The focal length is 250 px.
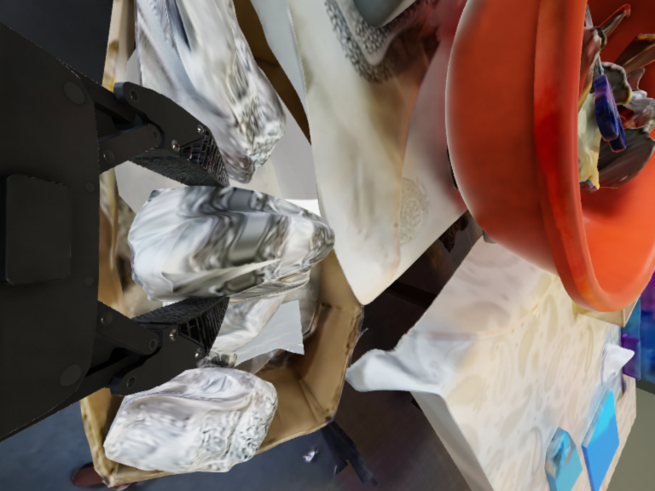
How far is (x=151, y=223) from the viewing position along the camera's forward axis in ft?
0.487

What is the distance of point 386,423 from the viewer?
1378 millimetres

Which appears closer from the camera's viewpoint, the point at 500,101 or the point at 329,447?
the point at 500,101

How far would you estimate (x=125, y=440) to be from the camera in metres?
0.230

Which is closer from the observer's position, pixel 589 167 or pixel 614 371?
pixel 589 167

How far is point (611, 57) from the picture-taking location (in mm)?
337

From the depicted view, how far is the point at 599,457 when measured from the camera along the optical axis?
2.521 feet

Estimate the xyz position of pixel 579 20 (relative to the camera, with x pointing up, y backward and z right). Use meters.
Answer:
(0.110, -0.124, 0.123)

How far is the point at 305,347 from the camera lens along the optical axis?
1.324 ft

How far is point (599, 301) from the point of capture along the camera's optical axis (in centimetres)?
20.1

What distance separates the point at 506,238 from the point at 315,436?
4.229 ft

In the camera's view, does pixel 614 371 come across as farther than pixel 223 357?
Yes

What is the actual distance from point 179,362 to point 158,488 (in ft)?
3.863

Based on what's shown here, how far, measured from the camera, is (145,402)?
233mm

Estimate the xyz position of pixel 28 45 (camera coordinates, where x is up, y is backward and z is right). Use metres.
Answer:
(0.041, -0.052, -0.061)

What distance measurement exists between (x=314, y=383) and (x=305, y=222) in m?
0.288

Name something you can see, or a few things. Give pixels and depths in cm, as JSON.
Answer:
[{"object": "teal packet", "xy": [565, 473], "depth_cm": 57.9}, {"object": "dark blue rounded bar", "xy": [609, 133], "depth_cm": 21.4}]

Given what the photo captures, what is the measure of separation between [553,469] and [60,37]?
1.234 m
